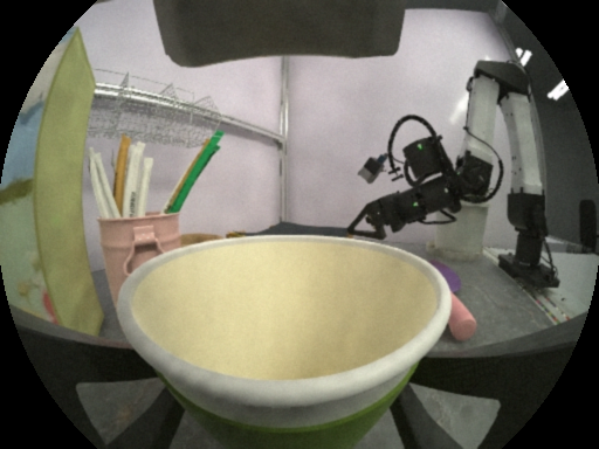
* **camera depth of the surface at column 470, row 229:** 36cm
* **the surface at column 383, row 221 depth:** 34cm
* **farther object (the surface at column 166, row 151 | the surface at column 238, row 138):** the surface at column 238, row 138
* **camera range to the plant pot saucer at column 436, row 251:** 42cm
